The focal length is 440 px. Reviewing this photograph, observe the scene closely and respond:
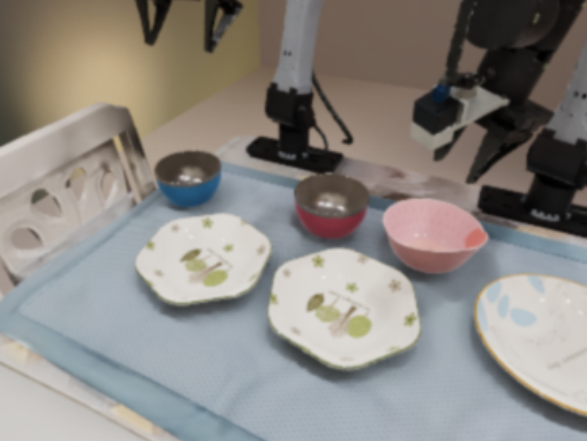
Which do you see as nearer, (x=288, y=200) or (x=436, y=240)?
(x=436, y=240)

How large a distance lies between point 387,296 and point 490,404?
0.163 meters

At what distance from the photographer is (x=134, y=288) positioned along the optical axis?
0.624m

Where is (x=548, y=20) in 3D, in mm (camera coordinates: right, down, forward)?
(208, -165, 370)

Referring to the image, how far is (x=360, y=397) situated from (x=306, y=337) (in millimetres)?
91

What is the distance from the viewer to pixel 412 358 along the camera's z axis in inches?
21.68

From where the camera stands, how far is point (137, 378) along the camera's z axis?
1.684 feet

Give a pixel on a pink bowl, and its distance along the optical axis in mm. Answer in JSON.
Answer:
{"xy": [423, 228], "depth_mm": 716}

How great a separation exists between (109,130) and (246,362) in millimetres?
491

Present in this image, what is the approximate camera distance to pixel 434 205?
705mm

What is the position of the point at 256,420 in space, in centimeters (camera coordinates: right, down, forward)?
(-4.2, 20.9, 48.3)

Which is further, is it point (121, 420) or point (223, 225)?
point (223, 225)

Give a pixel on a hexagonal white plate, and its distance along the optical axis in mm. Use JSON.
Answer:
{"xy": [313, 313], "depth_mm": 594}

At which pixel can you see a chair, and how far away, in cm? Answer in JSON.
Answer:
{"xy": [36, 155], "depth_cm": 65.8}

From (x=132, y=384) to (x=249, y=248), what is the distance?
9.94 inches

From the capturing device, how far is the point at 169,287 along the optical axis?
616 mm

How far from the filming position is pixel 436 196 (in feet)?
2.728

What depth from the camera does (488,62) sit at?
0.444 m

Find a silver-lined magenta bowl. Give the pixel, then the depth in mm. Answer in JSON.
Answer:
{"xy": [334, 207], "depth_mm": 772}

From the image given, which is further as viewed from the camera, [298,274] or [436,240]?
[436,240]

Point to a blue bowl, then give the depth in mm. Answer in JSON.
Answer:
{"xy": [191, 170], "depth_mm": 835}

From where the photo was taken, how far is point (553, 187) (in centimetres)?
71.9
